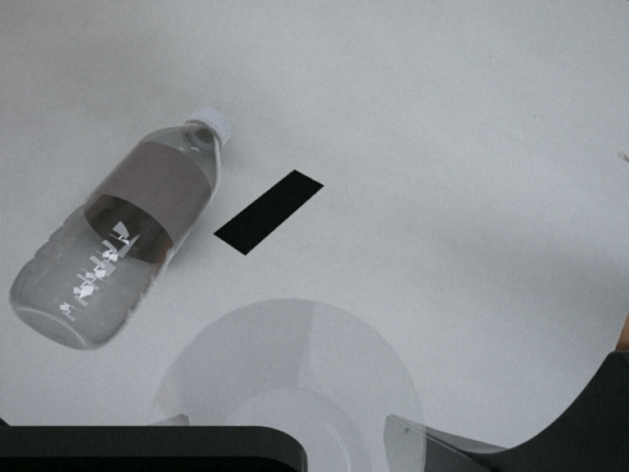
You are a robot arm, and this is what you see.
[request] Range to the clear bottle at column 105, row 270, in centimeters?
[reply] about 21.3 cm
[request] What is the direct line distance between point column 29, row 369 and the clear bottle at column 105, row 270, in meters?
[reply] about 0.075 m
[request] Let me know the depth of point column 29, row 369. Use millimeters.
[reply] about 233 mm
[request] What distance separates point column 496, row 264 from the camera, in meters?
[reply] about 0.296 m
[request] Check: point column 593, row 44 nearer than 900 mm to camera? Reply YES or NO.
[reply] YES
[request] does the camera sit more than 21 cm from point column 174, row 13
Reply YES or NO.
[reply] YES
